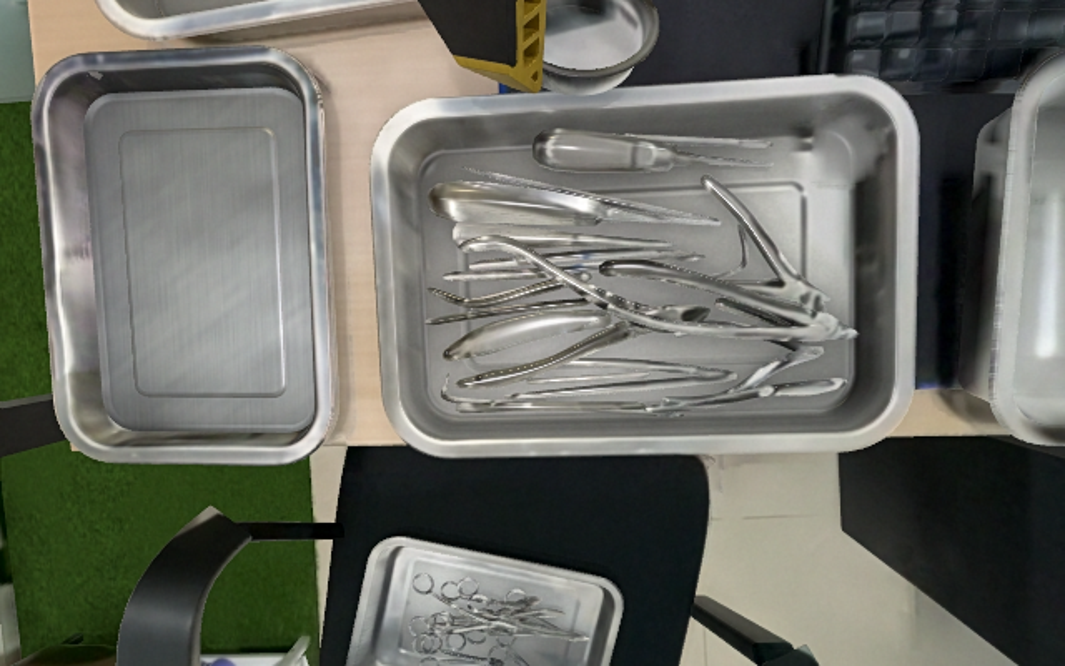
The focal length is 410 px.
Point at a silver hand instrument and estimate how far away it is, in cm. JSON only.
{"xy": [804, 390], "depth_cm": 26.1}
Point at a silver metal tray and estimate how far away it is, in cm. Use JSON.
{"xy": [167, 188], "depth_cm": 27.7}
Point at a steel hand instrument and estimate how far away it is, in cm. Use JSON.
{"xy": [651, 208], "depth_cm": 26.1}
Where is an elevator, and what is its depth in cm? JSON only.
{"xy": [571, 210], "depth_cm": 24.9}
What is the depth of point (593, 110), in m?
0.242
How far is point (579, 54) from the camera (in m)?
0.225
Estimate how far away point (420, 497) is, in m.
0.528
